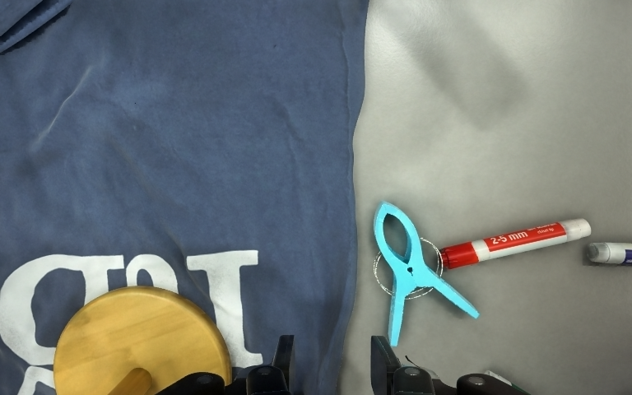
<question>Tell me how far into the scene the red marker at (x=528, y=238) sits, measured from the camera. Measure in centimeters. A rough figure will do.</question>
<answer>approximately 31cm</answer>
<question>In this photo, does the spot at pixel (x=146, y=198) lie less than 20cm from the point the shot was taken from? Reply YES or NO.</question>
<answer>NO</answer>
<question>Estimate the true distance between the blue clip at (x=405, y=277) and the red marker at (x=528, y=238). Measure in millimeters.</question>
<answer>approximately 106mm</answer>
